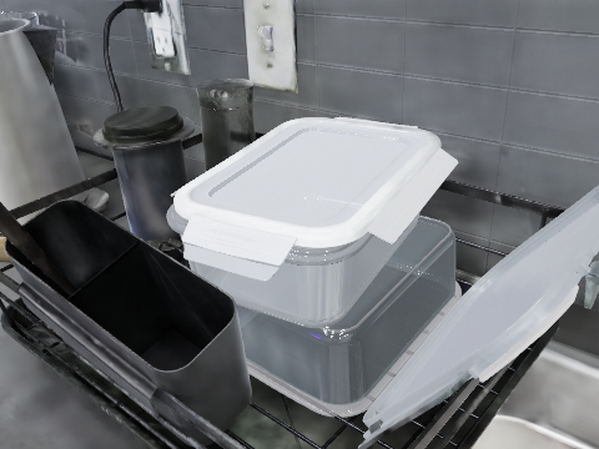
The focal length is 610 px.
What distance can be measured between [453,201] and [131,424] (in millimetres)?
363

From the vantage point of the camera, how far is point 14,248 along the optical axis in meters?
0.363

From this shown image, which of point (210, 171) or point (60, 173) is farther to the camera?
point (60, 173)

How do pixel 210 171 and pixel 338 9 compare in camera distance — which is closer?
pixel 210 171

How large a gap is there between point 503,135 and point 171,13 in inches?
15.96

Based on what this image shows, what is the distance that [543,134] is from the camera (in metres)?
0.515

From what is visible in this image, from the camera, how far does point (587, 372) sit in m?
0.484

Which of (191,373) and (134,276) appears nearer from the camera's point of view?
(191,373)

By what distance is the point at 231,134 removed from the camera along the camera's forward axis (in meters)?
0.581

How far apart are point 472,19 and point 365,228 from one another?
266 mm

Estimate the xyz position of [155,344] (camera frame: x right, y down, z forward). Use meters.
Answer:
(-0.098, 0.082, 0.409)

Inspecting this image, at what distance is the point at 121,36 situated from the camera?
785mm

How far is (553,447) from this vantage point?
44.0cm

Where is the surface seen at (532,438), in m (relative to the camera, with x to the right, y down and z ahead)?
(0.168, 0.155, 0.448)

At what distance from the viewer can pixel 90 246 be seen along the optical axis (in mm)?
409

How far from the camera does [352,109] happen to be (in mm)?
618

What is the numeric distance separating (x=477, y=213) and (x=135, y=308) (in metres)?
0.347
